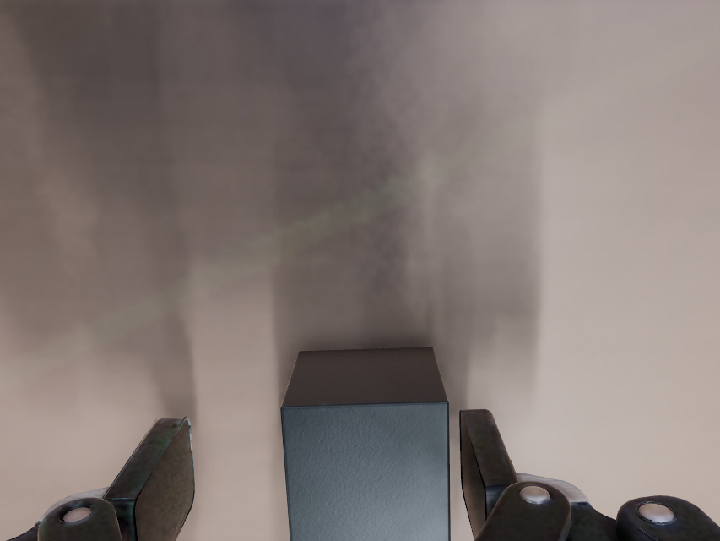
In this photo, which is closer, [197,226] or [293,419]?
[293,419]

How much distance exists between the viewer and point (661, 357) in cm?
16.8

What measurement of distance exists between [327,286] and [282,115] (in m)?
0.044

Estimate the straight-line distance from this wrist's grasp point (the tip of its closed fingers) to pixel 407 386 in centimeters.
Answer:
3.2

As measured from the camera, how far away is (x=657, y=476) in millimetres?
175

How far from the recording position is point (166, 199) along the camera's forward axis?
161 millimetres

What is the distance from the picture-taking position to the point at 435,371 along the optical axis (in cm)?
15.0

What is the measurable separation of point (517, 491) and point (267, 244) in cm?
8.5

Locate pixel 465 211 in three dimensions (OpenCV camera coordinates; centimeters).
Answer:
(2.6, -1.5, 16.0)

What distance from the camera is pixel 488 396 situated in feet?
0.561

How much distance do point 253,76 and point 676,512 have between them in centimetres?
12.5

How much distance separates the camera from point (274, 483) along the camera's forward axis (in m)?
0.177

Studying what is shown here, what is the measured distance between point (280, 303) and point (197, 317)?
2.2 centimetres

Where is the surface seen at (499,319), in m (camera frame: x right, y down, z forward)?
(0.036, 0.013, 0.166)

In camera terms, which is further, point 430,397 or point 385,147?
point 385,147

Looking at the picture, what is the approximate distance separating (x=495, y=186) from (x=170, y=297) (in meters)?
0.087

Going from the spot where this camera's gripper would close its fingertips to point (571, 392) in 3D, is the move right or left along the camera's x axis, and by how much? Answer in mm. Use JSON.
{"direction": "right", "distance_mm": 63}

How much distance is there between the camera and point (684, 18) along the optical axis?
0.491 ft

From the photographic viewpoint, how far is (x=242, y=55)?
15.3cm

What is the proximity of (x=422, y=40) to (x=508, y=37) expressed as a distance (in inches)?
0.80

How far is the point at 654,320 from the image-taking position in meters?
0.166

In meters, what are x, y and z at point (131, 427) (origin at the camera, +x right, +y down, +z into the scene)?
(-0.062, 0.042, 0.174)

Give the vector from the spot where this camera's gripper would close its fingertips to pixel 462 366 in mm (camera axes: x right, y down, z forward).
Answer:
(34, -18, 8)

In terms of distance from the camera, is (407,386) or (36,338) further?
(36,338)
